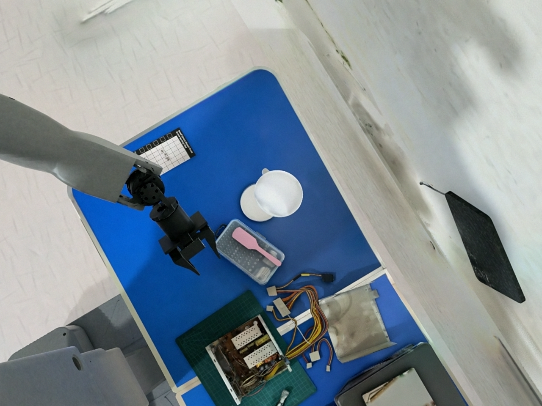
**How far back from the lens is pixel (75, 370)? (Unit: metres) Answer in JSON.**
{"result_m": 0.86}

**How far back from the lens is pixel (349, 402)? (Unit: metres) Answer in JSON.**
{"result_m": 1.24}

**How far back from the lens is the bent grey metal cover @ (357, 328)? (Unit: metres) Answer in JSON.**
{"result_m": 1.32}

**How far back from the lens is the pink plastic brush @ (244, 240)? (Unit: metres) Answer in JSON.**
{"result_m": 1.29}

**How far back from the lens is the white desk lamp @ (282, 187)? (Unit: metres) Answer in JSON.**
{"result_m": 1.14}

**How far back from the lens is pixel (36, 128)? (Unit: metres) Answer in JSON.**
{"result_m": 0.91}

